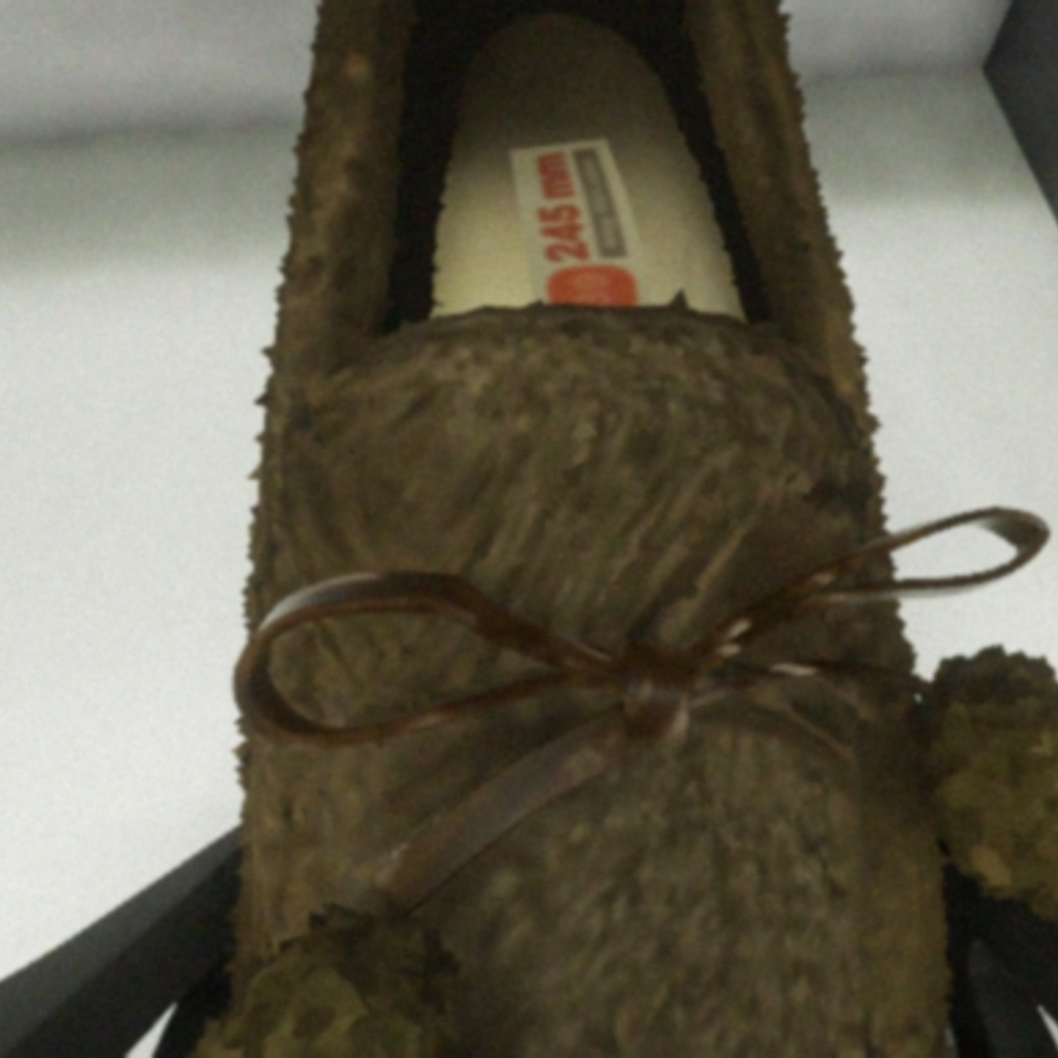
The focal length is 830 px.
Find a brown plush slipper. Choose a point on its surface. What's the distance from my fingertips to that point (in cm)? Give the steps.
Where the fingertips would meet: pixel (599, 852), depth ≈ 10.6 cm
Brown plush slipper: pixel (657, 398), depth ≈ 7.0 cm
Ahead = object depth - fingertip depth = 7.0 - 10.6 = -3.6 cm
Right of the fingertips ≈ 0.4 cm
Down from the fingertips ≈ -5.2 cm
Distance = √(ahead² + right² + down²) = √((-3.6)² + 0.4² + (-5.2)²) = 6.3 cm
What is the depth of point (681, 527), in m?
0.072
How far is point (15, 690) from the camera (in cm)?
14.9
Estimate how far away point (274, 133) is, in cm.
21.5
